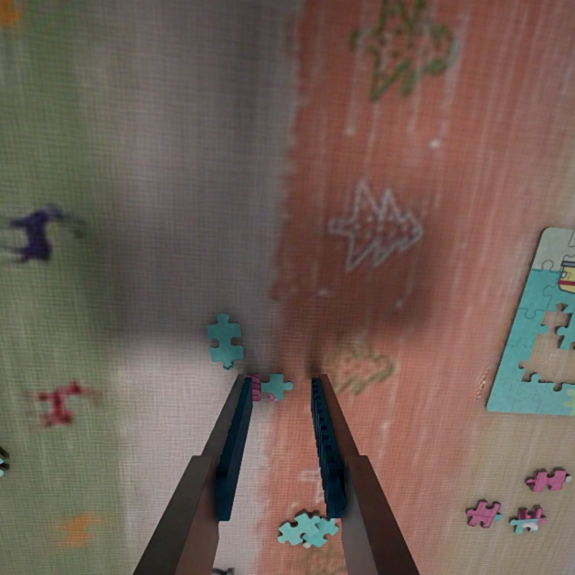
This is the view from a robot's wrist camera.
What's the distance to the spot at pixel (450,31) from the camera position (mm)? 98mm
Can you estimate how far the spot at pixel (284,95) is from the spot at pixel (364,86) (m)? 0.033m
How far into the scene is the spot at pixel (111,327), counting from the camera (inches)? 4.6in
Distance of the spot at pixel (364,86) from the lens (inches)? 3.9in
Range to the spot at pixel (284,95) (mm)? 99mm
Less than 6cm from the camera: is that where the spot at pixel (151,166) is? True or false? false
